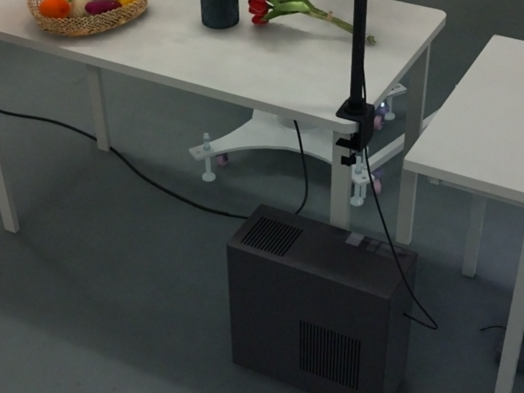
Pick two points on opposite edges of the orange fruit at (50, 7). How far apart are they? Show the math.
Actual size ≈ 7.7 cm
Endpoints: (38, 7), (70, 7)
Apparent size = 70 − 38 = 32 px
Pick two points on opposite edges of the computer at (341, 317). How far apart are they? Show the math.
Actual size ≈ 46.5 cm
Endpoints: (227, 280), (409, 339)
Apparent size = √((409 − 227)² + (339 − 280)²) = 191 px
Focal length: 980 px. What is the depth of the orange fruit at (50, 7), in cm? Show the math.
Depth = focal length × actual size / apparent size = 980 × 7.7 / 32 = 235.8 cm
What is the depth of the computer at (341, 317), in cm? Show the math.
Depth = focal length × actual size / apparent size = 980 × 46.5 / 191 = 238.6 cm
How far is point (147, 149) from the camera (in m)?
3.375
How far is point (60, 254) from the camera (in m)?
2.943
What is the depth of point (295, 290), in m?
2.292
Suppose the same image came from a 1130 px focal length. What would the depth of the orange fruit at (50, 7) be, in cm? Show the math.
Depth = focal length × actual size / apparent size = 1130 × 7.7 / 32 = 271.9 cm
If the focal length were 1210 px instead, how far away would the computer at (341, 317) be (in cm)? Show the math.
Depth = focal length × actual size / apparent size = 1210 × 46.5 / 191 = 294.6 cm
